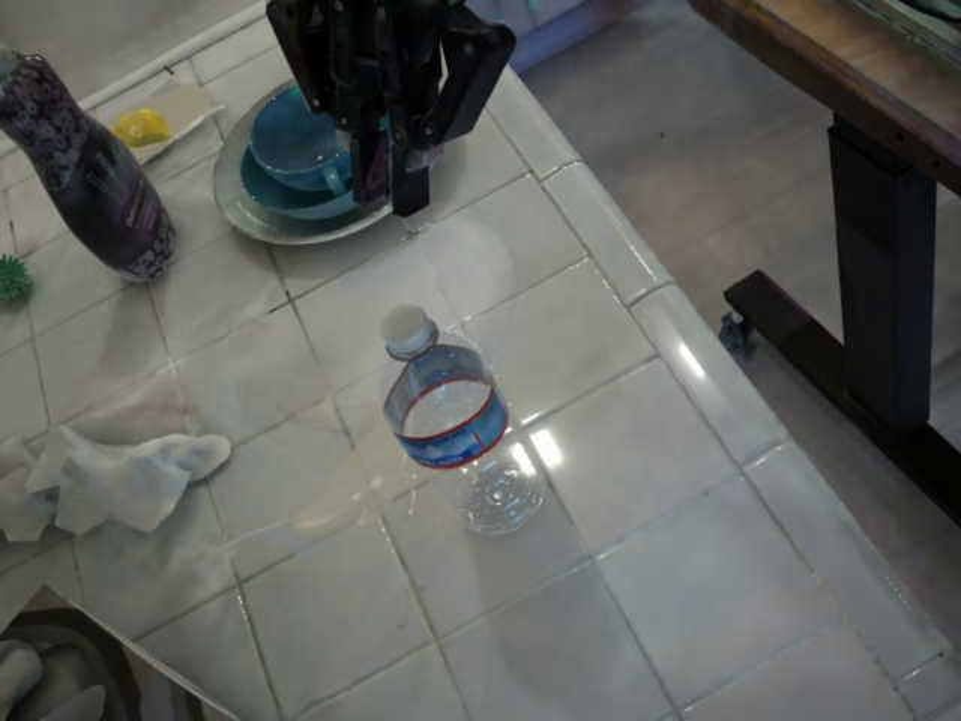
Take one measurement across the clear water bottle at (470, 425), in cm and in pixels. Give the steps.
Real size ≈ 6.5 cm
Edges: (416, 463), (506, 401)
Apparent size = √((506 - 416)² + (463 - 401)²) = 109 px
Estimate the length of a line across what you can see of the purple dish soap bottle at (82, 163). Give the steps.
Real size ≈ 21.3 cm
Edges: (16, 66), (158, 276)
Apparent size = √((158 - 16)² + (276 - 66)²) = 254 px
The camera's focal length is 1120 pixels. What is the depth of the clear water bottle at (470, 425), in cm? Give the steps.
Depth = focal length × real size / apparent size = 1120 × 6.5 / 109 = 66.8 cm
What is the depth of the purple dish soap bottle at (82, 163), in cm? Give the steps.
Depth = focal length × real size / apparent size = 1120 × 21.3 / 254 = 93.9 cm
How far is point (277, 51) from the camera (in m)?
1.128
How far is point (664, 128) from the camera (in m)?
2.198
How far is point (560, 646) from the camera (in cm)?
68.7
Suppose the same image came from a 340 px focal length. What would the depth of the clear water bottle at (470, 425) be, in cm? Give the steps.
Depth = focal length × real size / apparent size = 340 × 6.5 / 109 = 20.3 cm
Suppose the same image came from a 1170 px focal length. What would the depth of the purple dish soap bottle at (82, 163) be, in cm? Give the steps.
Depth = focal length × real size / apparent size = 1170 × 21.3 / 254 = 98.1 cm
